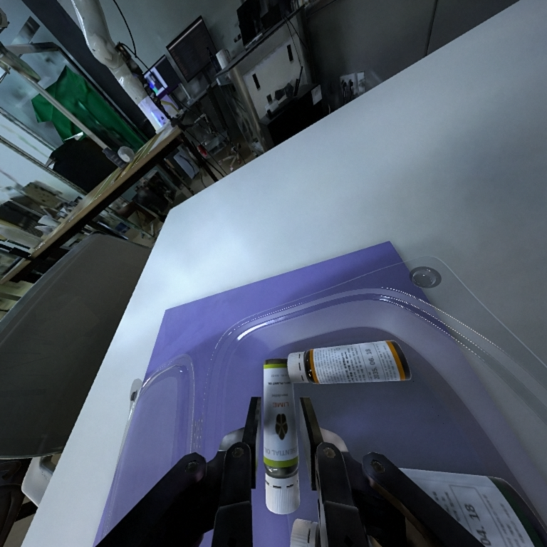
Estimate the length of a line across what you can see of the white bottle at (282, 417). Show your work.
True size: about 2.3 cm
Opposite edges: (263, 417), (295, 417)
Size in pixels = 295 - 263 = 32 px
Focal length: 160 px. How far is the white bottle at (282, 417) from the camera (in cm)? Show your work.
Distance from the camera = focal length * true size / size in pixels = 160 * 2.3 / 32 = 11.5 cm
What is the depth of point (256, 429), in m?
0.09
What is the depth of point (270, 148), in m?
1.51
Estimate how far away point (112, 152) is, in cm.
112.6
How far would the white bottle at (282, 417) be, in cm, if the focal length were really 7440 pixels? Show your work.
Distance from the camera = focal length * true size / size in pixels = 7440 * 2.3 / 32 = 534.8 cm
